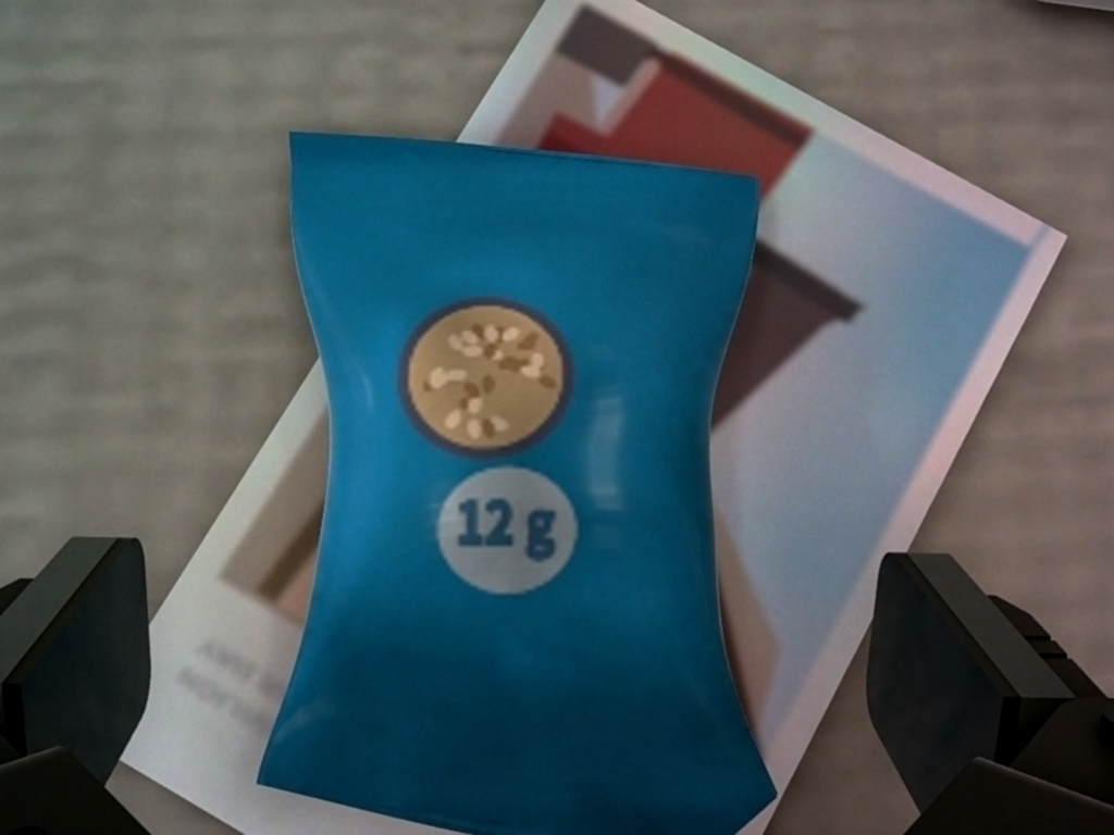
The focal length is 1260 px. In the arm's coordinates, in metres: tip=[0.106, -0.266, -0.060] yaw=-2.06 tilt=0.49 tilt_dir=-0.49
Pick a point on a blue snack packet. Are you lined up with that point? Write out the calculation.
Blue snack packet: pixel (537, 670)
Where the gripper would land: (513, 604)
Gap right in the image ≈ 0.003 m
Gap up in the image ≈ -0.008 m
Image right, in the arm's axes = (cos(yaw), sin(yaw)) = (cos(-2.06), sin(-2.06)) = (-0.470, -0.883)
Image up, in the arm's axes = (-sin(yaw), cos(yaw)) = (0.883, -0.470)
Move = gap right × image right + gap up × image up = 0.003 × (-0.470, -0.883) + (-0.008) × (0.883, -0.470) = (-0.008, 0.001) m
New position = tip + move = (0.106, -0.266) + (-0.008, 0.001) = (0.098, -0.265) m
Distance to move = √((-0.008)² + 0.001²) = 0.008 m
Lined up (within 0.02 m)? 0.008 < 0.02, so yes
